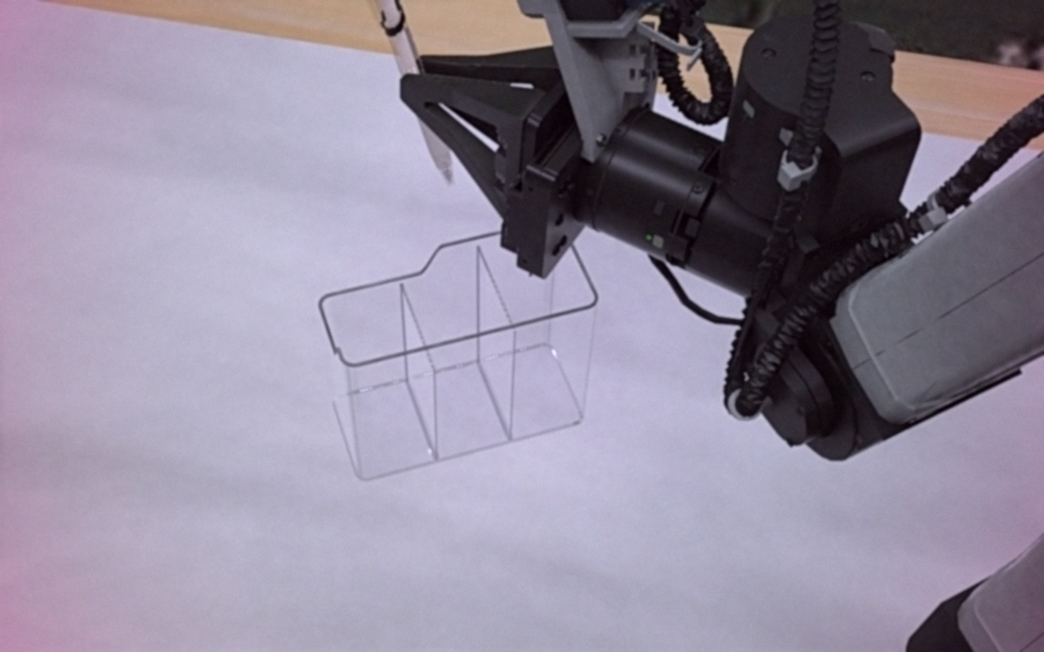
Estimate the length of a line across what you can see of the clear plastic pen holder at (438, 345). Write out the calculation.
True size ≈ 13.7 cm
Opposite edges: (331, 382), (596, 311)
Size in pixels = √((596 − 331)² + (382 − 311)²) = 274 px
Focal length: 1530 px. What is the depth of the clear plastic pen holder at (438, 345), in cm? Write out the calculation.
Depth = focal length × true size / size in pixels = 1530 × 13.7 / 274 = 76.5 cm
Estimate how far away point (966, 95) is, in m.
1.019
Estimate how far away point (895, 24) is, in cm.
203.5
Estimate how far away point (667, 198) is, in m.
0.628
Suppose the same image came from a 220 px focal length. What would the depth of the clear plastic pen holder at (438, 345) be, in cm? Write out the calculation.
Depth = focal length × true size / size in pixels = 220 × 13.7 / 274 = 11.0 cm
